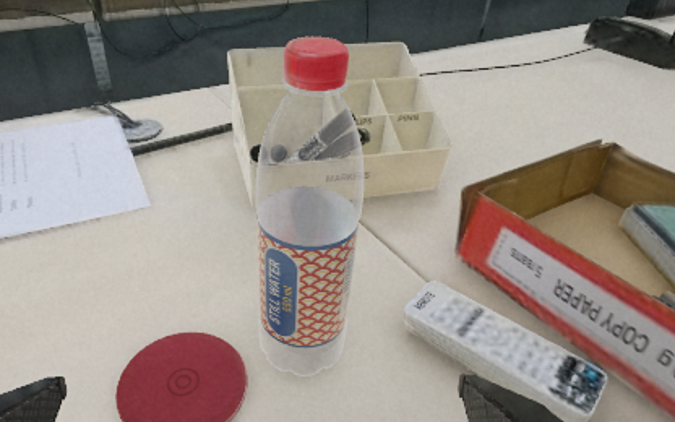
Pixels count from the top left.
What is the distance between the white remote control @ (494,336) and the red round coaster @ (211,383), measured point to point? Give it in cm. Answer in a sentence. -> The segment joining the white remote control @ (494,336) and the red round coaster @ (211,383) has a length of 20.6 centimeters.
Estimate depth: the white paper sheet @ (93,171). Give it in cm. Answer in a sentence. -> The range from the camera to the white paper sheet @ (93,171) is 51.3 centimeters.
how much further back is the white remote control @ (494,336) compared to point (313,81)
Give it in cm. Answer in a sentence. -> From the camera, the white remote control @ (494,336) is more distant than point (313,81) by 13.0 centimeters.
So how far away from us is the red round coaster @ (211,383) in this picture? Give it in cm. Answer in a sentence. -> The red round coaster @ (211,383) has a depth from the camera of 32.3 centimeters.
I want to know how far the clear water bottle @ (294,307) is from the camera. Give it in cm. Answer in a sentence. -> The scene depth at the clear water bottle @ (294,307) is 29.6 centimeters.
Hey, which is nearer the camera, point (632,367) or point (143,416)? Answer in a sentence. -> In this photo, of point (632,367) and point (143,416), the one closer to the camera is point (143,416).
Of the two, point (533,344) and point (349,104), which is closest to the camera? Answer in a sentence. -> Of point (349,104) and point (533,344), the one nearer the lens is point (533,344).
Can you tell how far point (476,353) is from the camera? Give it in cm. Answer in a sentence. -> Point (476,353) has a depth from the camera of 34.5 centimeters.
